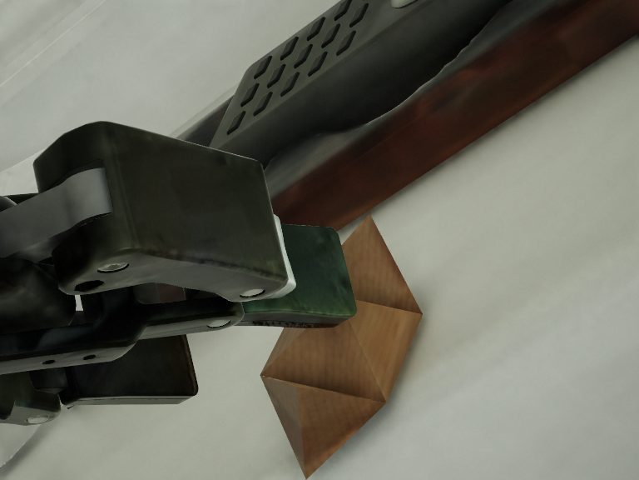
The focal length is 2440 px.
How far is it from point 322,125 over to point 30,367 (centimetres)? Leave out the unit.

22.0

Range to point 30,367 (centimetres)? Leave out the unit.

49.8

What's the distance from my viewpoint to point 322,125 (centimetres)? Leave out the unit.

70.1

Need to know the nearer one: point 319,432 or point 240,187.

point 240,187

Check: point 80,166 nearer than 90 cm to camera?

Yes.

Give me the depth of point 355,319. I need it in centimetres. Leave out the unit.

57.7

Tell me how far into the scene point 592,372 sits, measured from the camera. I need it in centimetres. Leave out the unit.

55.2

